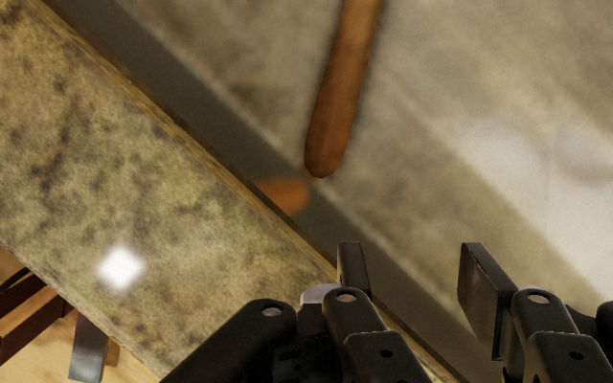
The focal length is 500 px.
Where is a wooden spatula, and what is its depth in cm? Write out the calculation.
Pixel: (321, 153)
Edges: (321, 81), (360, 92)
Span in pixels = sqrt((360 - 321)^2 + (92 - 81)^2) = 41 px
Real span: about 2.8 cm
Distance from the camera = focal length * real span / span in pixels = 500 * 2.8 / 41 = 34.1 cm
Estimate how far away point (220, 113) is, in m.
0.31
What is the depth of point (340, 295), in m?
0.13
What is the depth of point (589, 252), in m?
0.37
